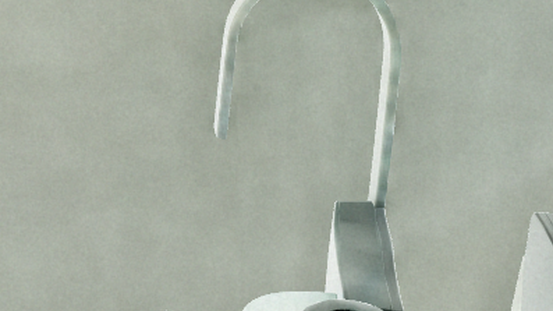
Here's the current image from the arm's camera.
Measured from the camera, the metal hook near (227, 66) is 16 centimetres away.
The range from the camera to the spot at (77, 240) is 22 centimetres.
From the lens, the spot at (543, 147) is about 21 centimetres away.
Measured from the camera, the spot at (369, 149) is 21 centimetres away.
